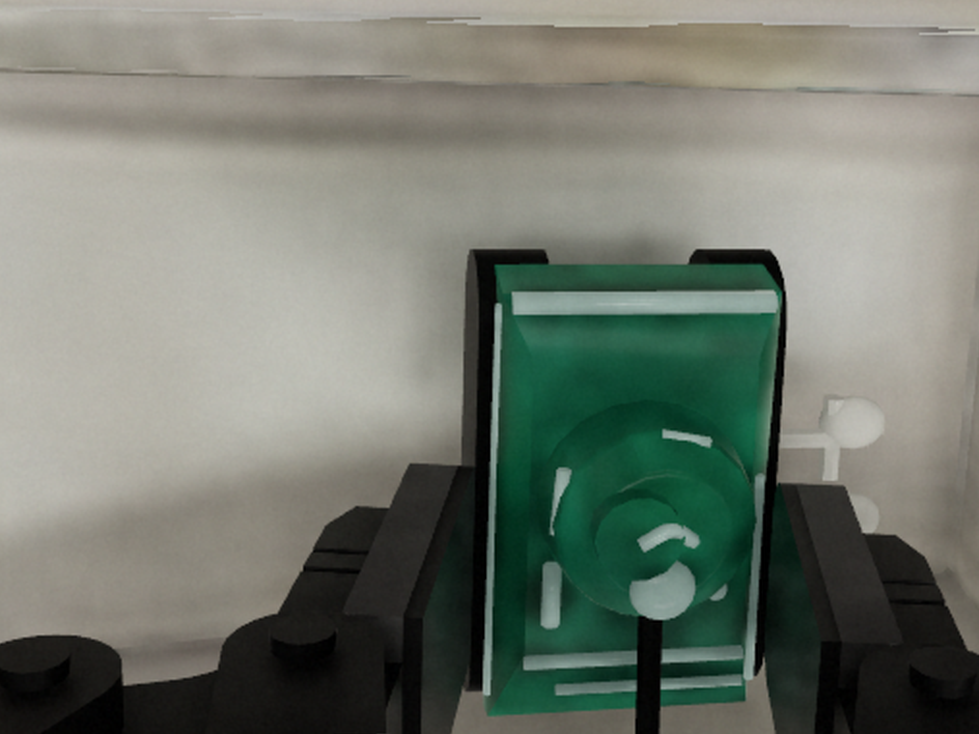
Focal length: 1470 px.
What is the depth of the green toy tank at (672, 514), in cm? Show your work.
Actual size ≈ 4.8 cm
Edge pixels: (672, 264), (672, 704)
Size in the image = 704 - 264 = 440 px
Distance from the camera = focal length × actual size / size in the image = 1470 × 4.8 / 440 = 16.0 cm
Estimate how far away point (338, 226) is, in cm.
17.7
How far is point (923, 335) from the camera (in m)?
0.196
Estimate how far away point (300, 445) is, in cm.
18.6
